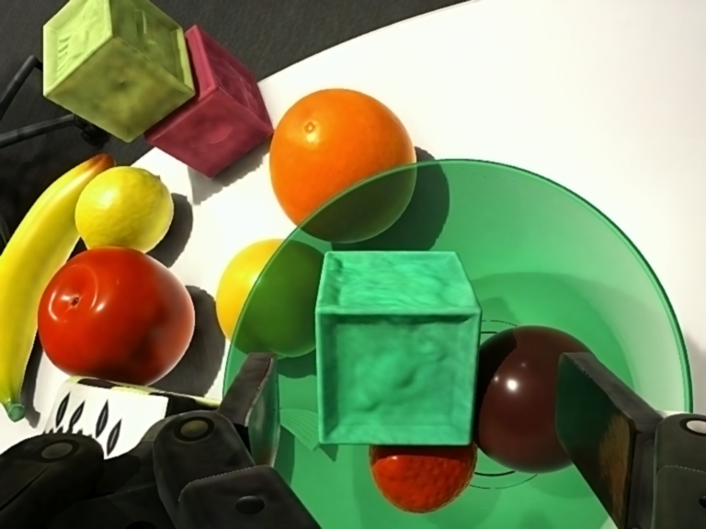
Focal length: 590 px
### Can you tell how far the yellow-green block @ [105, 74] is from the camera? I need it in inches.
11.8 in

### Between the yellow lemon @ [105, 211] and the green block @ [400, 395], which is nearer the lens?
the green block

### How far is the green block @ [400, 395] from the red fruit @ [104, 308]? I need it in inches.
6.3 in

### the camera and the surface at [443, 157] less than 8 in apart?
no

